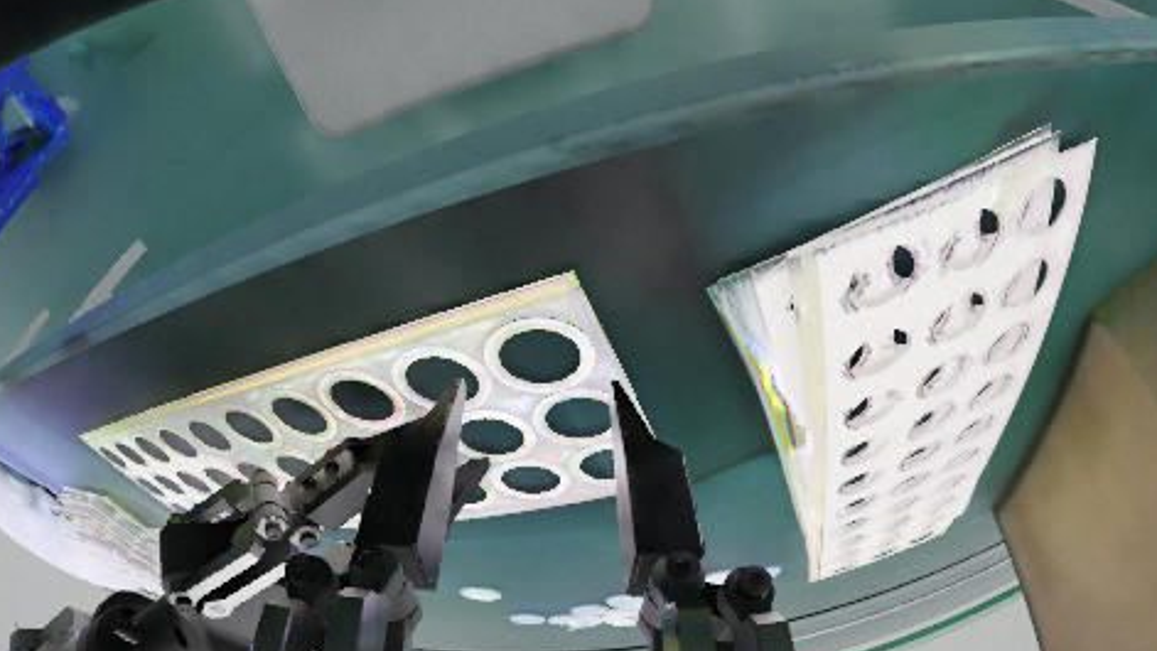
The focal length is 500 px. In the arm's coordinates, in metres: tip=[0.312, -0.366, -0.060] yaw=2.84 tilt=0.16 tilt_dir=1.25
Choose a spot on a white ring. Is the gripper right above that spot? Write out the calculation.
White ring: at (576, 377)
Spot straight below the gripper: (538, 346)
Gap right in the image ~ 0.012 m
Gap up in the image ~ -0.010 m
Image right, in the arm's axes = (cos(yaw), sin(yaw)) = (cos(2.84), sin(2.84)) = (-0.955, 0.297)
Image up, in the arm's axes = (-sin(yaw), cos(yaw)) = (-0.297, -0.955)
Move = gap right * image right + gap up * image up = 0.012 * (-0.955, 0.297) + (-0.010) * (-0.297, -0.955) = (-0.008, 0.013) m
New position = tip + move = (0.312, -0.366) + (-0.008, 0.013) = (0.304, -0.353) m
Distance to move = sqrt((-0.008)**2 + 0.013**2) = 0.015 m
Lined up (within 0.02 m)? 0.015 < 0.02, so yes
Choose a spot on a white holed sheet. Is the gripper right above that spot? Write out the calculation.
White holed sheet: at (288, 379)
Spot straight below the gripper: (538, 346)
Gap right in the image ~ -0.092 m
Gap up in the image ~ -0.017 m
Image right, in the arm's axes = (cos(yaw), sin(yaw)) = (cos(2.84), sin(2.84)) = (-0.955, 0.297)
Image up, in the arm's axes = (-sin(yaw), cos(yaw)) = (-0.297, -0.955)
Move = gap right * image right + gap up * image up = -0.092 * (-0.955, 0.297) + (-0.017) * (-0.297, -0.955) = (0.093, -0.011) m
New position = tip + move = (0.312, -0.366) + (0.093, -0.011) = (0.405, -0.377) m
Distance to move = sqrt(0.093**2 + (-0.011)**2) = 0.094 m
Lined up (within 0.02 m)? 0.094 >= 0.02, so no
